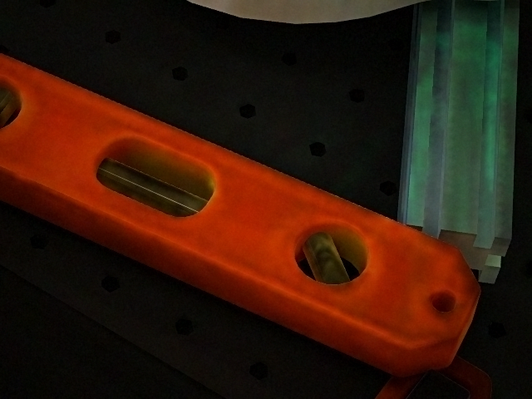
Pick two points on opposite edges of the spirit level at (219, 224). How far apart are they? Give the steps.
True span ~ 4.1 cm
Endpoints: (193, 286), (248, 158)
Span in pixels = sqrt((248 - 193)**2 + (286 - 158)**2) = 139 px
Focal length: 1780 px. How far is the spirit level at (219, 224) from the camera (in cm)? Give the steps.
Depth = focal length * true span / span in pixels = 1780 * 4.1 / 139 = 52.5 cm
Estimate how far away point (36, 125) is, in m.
0.520
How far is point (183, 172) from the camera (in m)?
0.523
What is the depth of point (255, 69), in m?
0.566
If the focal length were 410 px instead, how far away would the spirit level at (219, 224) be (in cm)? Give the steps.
Depth = focal length * true span / span in pixels = 410 * 4.1 / 139 = 12.1 cm
